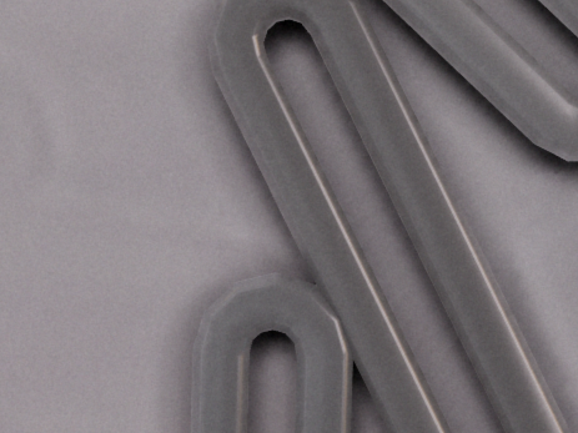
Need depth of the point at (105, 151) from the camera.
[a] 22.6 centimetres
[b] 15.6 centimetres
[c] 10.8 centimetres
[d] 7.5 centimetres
c
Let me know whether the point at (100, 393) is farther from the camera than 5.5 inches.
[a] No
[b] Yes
a
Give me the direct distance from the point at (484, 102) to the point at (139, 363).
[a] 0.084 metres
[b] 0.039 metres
b
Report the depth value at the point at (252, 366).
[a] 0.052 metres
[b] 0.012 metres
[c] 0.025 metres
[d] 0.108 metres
d
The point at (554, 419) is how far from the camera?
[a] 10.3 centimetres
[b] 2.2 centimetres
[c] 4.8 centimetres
a
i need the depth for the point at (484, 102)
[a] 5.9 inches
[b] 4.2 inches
b
